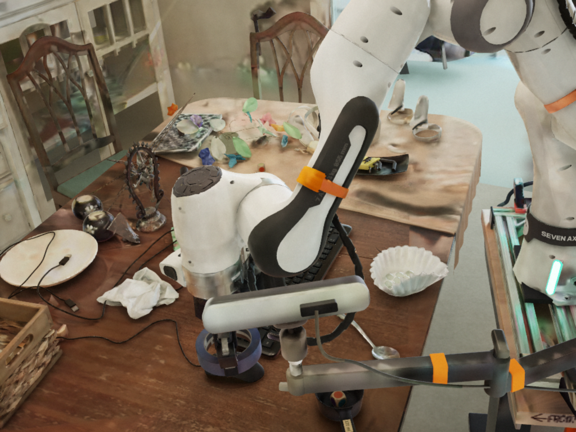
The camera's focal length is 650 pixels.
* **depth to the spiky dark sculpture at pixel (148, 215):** 63.5in.
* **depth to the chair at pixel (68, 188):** 99.6in.
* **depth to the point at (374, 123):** 32.9in.
